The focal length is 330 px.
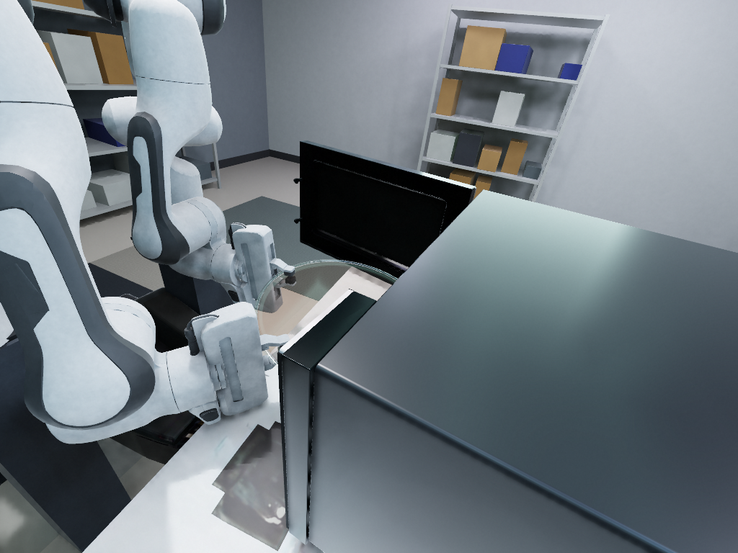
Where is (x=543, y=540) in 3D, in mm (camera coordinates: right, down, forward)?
(102, 154, 191)

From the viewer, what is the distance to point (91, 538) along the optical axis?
91.8 centimetres

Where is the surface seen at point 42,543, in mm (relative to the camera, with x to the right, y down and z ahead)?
(-949, 775, 949)

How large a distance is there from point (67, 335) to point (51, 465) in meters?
0.749

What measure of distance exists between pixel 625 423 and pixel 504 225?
1.133 feet

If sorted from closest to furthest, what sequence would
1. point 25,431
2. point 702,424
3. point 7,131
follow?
point 702,424, point 7,131, point 25,431

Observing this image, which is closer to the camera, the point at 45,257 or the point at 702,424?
the point at 702,424

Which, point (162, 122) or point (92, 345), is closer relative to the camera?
point (92, 345)

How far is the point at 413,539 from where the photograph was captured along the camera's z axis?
264 millimetres

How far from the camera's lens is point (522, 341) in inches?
10.85

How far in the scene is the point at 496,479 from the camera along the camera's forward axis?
0.188 metres

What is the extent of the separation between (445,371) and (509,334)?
8.3 cm

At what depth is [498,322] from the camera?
0.294 metres

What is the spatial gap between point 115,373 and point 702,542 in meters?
0.439

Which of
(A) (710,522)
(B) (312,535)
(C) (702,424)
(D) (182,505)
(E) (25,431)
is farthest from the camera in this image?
(E) (25,431)

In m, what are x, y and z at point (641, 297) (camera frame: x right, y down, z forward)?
(0.305, 0.024, 0.366)

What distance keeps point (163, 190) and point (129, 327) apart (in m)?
0.285

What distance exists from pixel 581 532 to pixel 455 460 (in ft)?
0.229

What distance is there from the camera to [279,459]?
490mm

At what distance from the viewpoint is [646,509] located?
171mm

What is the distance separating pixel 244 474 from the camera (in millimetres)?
466

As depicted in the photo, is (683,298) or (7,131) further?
(683,298)

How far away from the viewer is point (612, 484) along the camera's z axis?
181 mm
